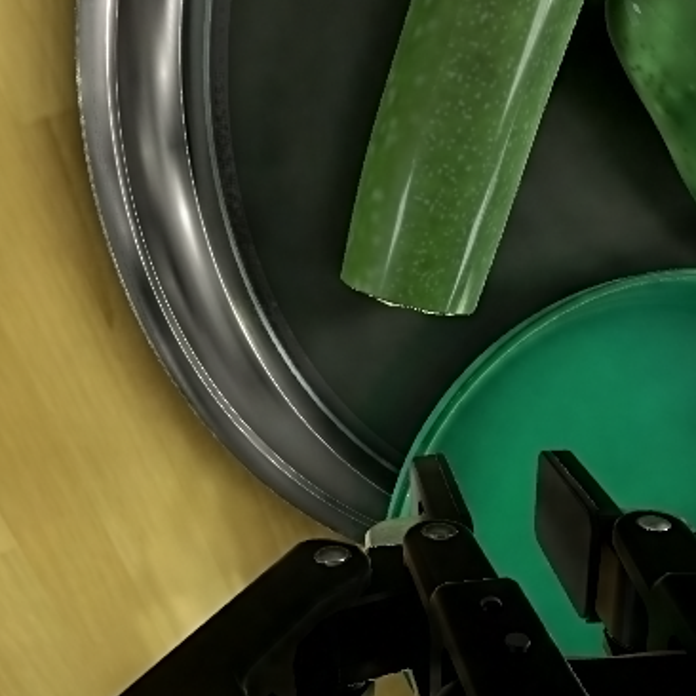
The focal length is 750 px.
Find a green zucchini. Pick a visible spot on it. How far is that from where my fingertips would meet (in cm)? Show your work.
Where the fingertips would meet: pixel (490, 492), depth ≈ 17.1 cm
Green zucchini: pixel (423, 200), depth ≈ 18.8 cm
Forward = object depth - fingertip depth = 18.8 - 17.1 = 1.7 cm
Right of the fingertips ≈ -1.3 cm
Down from the fingertips ≈ -7.2 cm
Total distance = √(forward² + right² + down²) = √(1.7² + (-1.3)² + (-7.2)²) = 7.5 cm
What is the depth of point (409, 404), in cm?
25.0
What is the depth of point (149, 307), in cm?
21.1
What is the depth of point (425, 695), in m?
0.12
